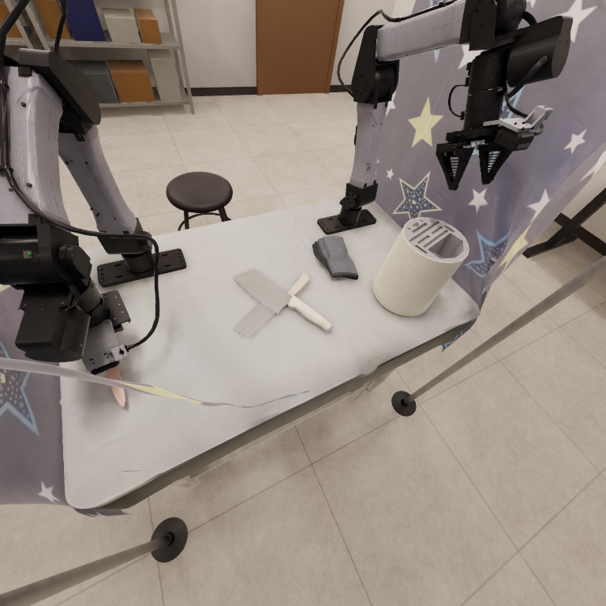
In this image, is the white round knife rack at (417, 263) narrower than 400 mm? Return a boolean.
True
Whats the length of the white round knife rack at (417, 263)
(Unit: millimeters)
245 mm.
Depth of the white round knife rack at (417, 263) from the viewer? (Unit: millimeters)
585 mm.
